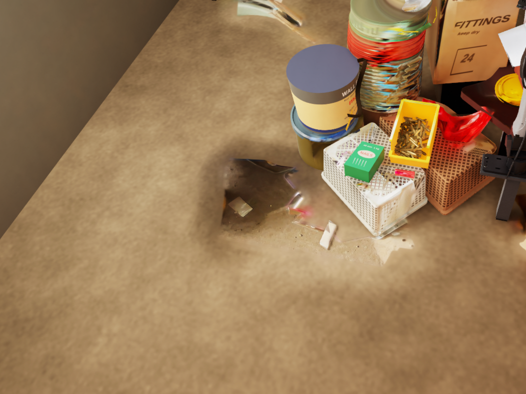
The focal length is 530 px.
Prompt: What gripper opening do I need for the green nail box at (361, 167) in m?
Response: My estimate is 0.11m.

Prompt: I'm wondering how far the green nail box at (361, 167) is from the white upturned basket at (406, 193). Answer in m.
Response: Straight line: 0.19m.

Prompt: How far do you reckon the paint pail at (330, 106) is from the red plastic bag at (468, 126) in m?
Response: roughly 0.49m

